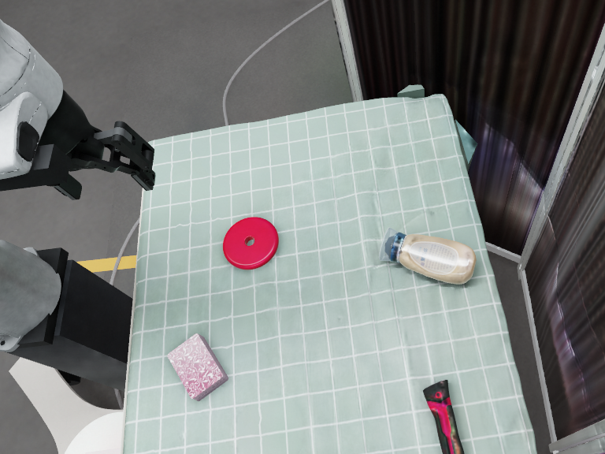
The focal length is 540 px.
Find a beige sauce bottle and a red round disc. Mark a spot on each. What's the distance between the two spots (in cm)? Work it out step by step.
Beige sauce bottle: pixel (461, 261), depth ≈ 84.7 cm
Red round disc: pixel (243, 229), depth ≈ 95.4 cm
Offset in the image plane ≈ 36.5 cm
Depth offset = 95.4 - 84.7 = 10.7 cm
Straight-line distance = √(offset in the image plane² + depth offset²) = √(36.5² + 10.7²) = 38.0 cm
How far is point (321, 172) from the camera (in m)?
1.006
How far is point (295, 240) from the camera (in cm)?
95.0
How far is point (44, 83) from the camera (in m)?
0.477
